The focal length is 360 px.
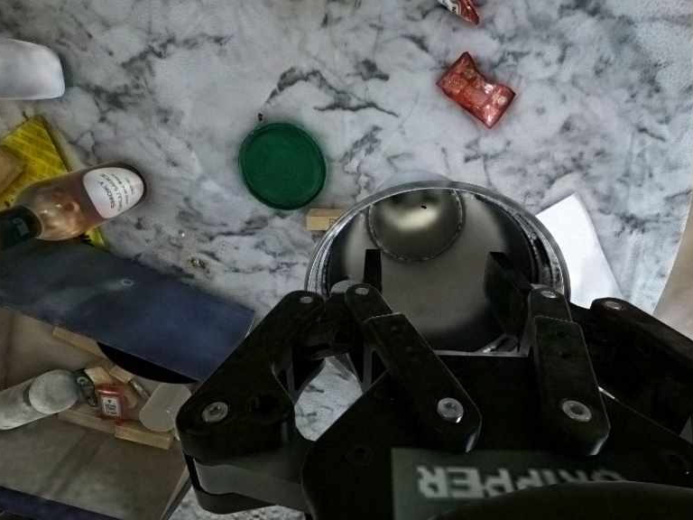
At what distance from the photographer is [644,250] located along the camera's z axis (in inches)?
14.56

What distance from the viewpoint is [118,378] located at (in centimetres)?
47.9

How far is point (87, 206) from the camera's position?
0.307 metres

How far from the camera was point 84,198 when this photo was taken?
305 mm

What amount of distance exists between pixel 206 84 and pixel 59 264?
23.0 centimetres

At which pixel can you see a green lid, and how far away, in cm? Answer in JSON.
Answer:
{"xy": [282, 157], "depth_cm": 35.6}

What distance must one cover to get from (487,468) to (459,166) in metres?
0.325

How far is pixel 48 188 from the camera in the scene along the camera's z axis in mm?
288

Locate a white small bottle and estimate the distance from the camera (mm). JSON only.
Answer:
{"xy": [16, 405], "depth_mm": 465}

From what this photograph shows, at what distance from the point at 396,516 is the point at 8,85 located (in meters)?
0.386

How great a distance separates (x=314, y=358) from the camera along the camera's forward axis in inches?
4.81

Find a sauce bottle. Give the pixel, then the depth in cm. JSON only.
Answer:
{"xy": [127, 187], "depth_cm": 35.3}

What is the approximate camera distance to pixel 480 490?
6.2 centimetres

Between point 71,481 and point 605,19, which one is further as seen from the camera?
point 71,481

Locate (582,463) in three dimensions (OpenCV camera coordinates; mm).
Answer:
(45, 39, 66)

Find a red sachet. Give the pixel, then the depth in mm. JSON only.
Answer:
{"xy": [466, 95], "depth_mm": 312}

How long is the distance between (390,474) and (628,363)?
96 millimetres

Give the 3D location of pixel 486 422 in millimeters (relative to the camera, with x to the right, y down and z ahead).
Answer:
(30, 35, 75)

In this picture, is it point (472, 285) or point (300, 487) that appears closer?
point (300, 487)

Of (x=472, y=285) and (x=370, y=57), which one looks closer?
(x=472, y=285)

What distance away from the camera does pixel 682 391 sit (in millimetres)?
98
